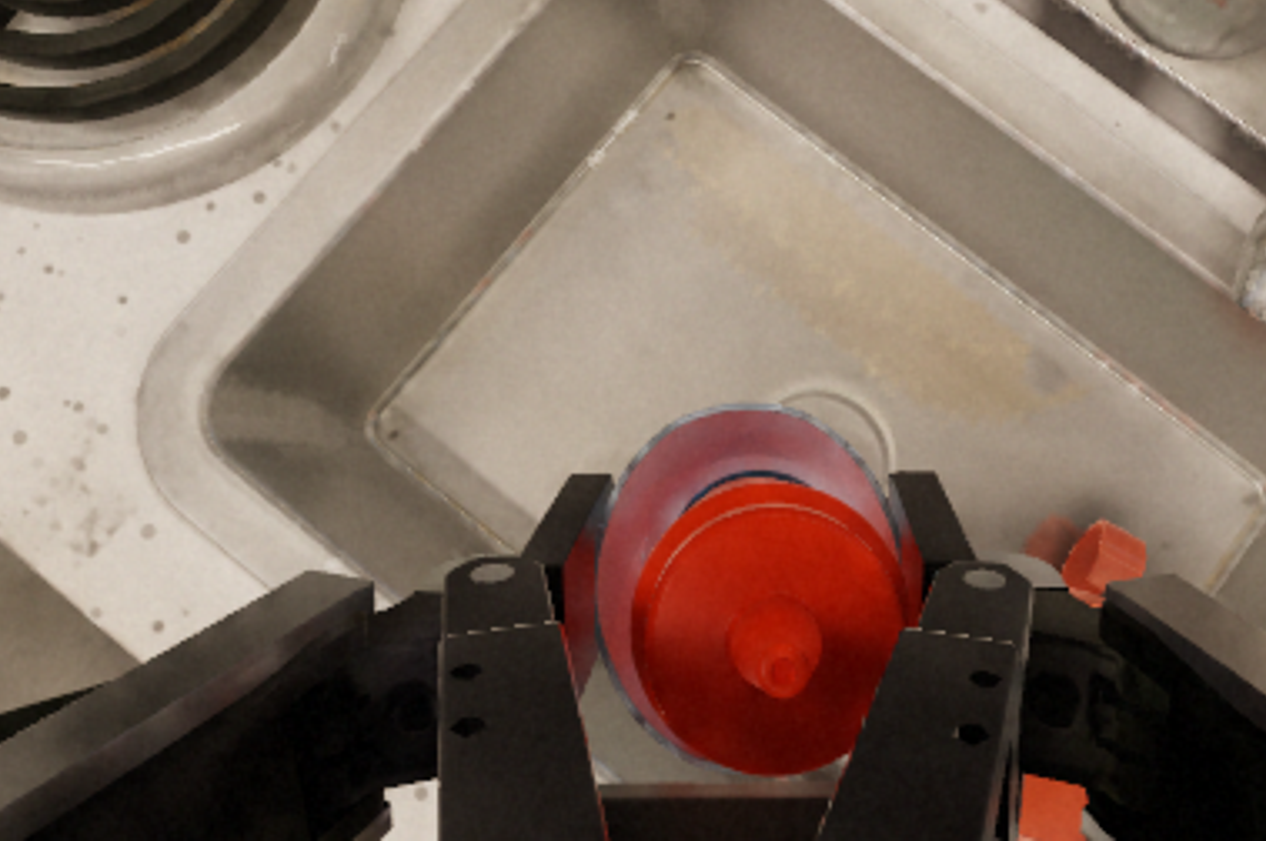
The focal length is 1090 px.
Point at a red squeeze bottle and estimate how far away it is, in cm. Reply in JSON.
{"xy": [766, 592], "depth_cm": 12.5}
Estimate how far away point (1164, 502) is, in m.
0.295
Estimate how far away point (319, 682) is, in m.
0.116
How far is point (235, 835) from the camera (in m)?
0.104
